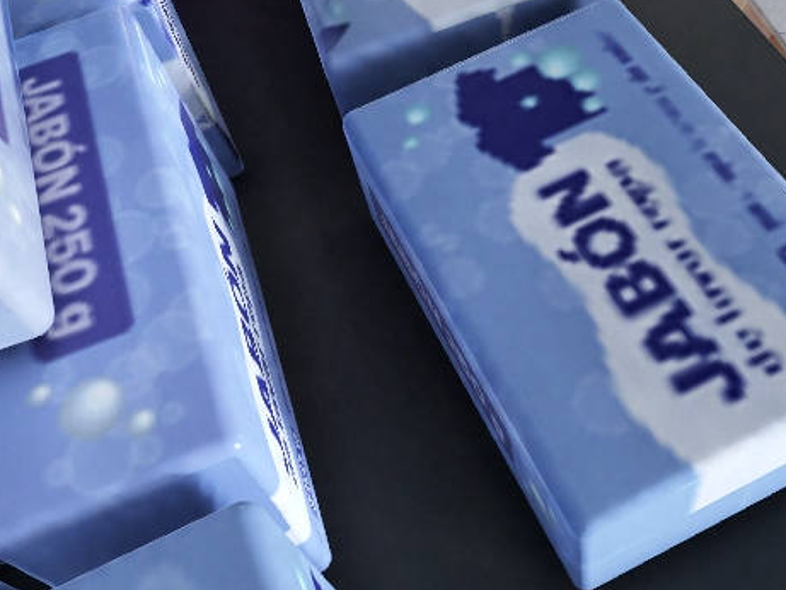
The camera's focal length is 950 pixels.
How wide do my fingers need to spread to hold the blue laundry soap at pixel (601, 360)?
About 6.6 cm

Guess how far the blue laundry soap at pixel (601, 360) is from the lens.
About 15.2 cm

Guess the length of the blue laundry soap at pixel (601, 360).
About 9.8 cm

